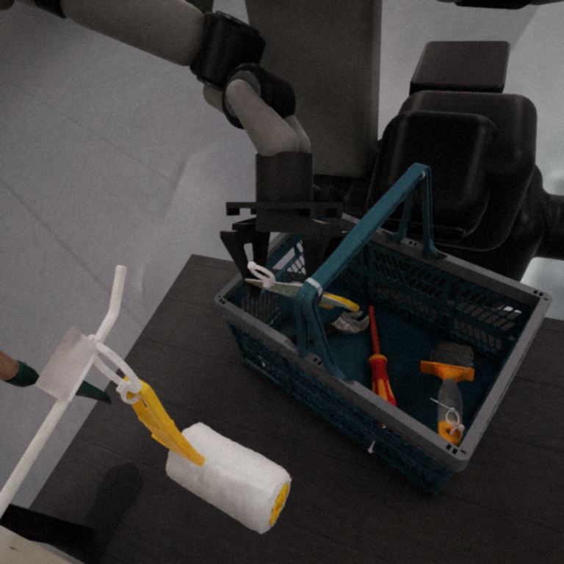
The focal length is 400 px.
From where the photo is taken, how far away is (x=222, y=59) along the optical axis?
377 millimetres

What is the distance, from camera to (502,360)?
19.37 inches

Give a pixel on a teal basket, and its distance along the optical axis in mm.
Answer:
[333,387], 399 mm

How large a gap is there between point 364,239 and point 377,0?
0.357 meters

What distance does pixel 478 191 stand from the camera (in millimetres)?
486

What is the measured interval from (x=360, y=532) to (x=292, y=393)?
16.8cm

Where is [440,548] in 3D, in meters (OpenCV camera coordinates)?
(0.161, 0.271, 0.408)

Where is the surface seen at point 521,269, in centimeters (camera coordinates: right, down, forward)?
(37.6, -1.9, 62.6)

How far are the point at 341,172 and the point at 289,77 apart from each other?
0.170m

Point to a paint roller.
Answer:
[219, 474]

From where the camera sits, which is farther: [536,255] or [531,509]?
[536,255]

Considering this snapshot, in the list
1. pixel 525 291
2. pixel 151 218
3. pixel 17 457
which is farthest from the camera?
pixel 151 218

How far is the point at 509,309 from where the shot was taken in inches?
59.74

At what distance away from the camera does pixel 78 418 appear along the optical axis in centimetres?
151.0

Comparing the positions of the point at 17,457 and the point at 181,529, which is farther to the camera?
the point at 17,457

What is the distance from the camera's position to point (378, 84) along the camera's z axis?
23.66 inches

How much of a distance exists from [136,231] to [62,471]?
5.860ft

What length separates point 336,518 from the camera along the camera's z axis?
0.438 meters

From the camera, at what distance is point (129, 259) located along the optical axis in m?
2.024
